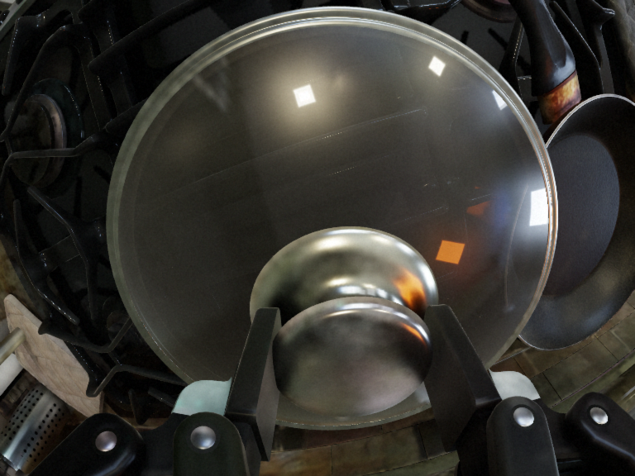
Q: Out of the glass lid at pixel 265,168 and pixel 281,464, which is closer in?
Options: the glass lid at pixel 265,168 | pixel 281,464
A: the glass lid at pixel 265,168
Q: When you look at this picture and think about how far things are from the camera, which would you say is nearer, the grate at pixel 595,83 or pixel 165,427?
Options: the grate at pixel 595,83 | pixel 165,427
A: pixel 165,427
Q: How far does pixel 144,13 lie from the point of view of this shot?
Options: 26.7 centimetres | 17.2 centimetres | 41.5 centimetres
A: 17.2 centimetres
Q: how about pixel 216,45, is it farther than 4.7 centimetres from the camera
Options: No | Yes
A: Yes
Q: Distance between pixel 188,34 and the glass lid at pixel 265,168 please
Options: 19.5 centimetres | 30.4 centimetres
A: 19.5 centimetres
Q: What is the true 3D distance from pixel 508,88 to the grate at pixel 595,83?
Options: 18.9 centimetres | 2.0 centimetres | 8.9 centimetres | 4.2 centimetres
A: 18.9 centimetres
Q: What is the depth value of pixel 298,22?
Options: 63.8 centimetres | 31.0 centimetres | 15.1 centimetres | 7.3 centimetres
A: 7.3 centimetres
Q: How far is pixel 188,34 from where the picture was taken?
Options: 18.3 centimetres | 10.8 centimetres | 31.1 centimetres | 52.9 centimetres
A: 18.3 centimetres
